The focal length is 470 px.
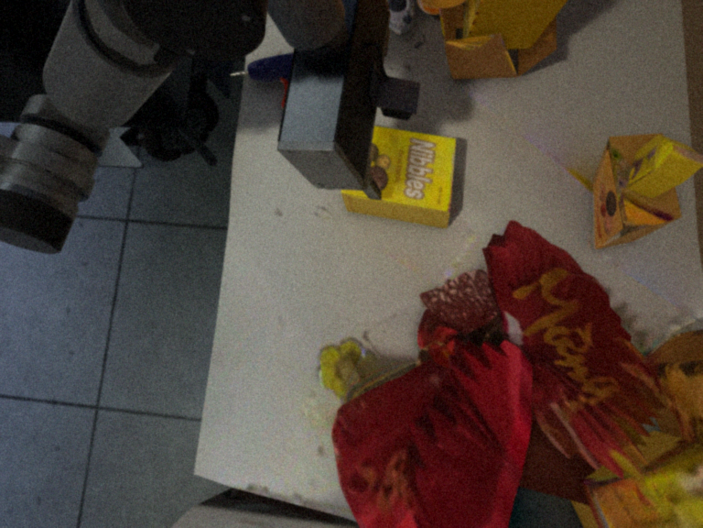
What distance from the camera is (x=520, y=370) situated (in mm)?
435

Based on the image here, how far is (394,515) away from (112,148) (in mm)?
834

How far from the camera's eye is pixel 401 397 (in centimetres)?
46.2

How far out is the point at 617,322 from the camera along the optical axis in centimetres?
49.1

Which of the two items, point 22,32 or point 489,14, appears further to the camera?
point 22,32

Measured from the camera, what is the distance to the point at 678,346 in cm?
48.2

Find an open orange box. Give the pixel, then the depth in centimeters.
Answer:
[647,214], 47.6 centimeters

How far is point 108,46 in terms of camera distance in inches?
9.82

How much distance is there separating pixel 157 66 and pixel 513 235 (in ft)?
1.330

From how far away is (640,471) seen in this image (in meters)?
0.414

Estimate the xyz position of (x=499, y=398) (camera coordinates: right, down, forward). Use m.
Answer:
(0.136, 0.123, 0.433)

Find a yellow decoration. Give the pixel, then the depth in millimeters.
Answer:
(338,363), 539 millimeters

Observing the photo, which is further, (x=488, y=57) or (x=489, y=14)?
(x=488, y=57)

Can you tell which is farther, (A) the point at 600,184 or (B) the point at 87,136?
(A) the point at 600,184

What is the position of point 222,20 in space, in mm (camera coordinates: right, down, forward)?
(-50, -94, 182)

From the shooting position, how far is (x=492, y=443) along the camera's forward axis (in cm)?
42.4

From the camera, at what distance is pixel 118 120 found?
32.5 centimetres

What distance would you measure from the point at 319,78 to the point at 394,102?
0.266 ft

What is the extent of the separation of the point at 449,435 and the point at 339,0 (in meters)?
0.365
